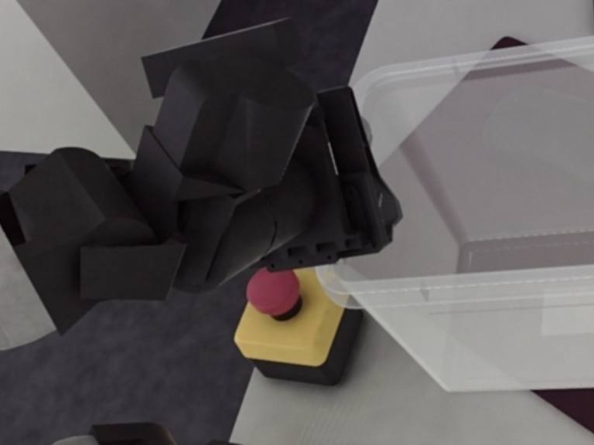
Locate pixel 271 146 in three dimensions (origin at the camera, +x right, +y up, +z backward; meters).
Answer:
(-0.013, 0.038, -0.644)

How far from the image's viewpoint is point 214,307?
2.078 m

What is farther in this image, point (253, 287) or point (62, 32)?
point (62, 32)

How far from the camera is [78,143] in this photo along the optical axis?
2388 mm

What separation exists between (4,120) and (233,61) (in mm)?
1832

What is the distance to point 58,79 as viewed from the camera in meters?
2.216

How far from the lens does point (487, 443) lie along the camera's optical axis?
0.900 m

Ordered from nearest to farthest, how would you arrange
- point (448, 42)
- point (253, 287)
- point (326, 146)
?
1. point (326, 146)
2. point (253, 287)
3. point (448, 42)

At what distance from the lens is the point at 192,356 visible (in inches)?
80.09

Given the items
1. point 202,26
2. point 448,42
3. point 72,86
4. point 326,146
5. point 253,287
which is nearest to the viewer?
point 326,146

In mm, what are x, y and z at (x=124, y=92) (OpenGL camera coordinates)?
(-309, 234, -2307)

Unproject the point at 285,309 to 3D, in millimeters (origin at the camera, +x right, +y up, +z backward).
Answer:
(-8, -64, -945)

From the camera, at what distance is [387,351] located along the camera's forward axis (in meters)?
0.980

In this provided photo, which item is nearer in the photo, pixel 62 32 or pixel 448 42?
pixel 448 42

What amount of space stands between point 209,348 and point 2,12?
644 mm

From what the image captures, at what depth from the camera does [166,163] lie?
0.647 meters

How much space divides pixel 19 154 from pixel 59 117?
21.2cm

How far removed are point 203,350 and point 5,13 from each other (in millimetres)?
639

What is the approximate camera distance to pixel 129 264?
632 millimetres

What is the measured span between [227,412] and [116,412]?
19.8 cm

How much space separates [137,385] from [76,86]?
0.536 meters

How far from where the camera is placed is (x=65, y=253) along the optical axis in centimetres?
61.7

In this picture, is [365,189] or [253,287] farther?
[253,287]
